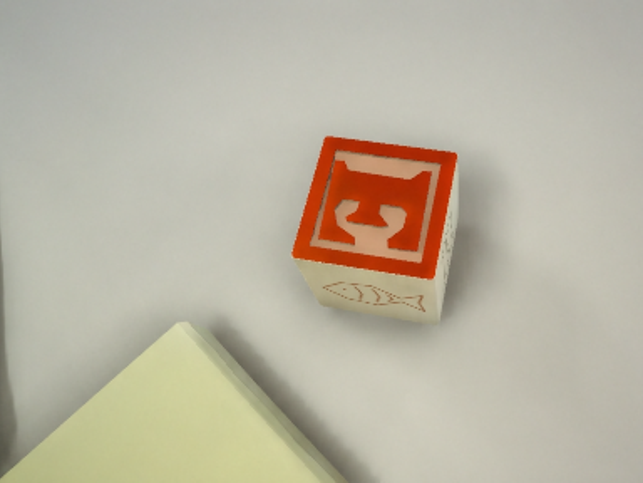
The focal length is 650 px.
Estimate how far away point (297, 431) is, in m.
0.143
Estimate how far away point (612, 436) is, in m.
0.142
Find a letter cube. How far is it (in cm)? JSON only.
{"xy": [401, 227], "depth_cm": 13.2}
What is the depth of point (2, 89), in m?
0.194
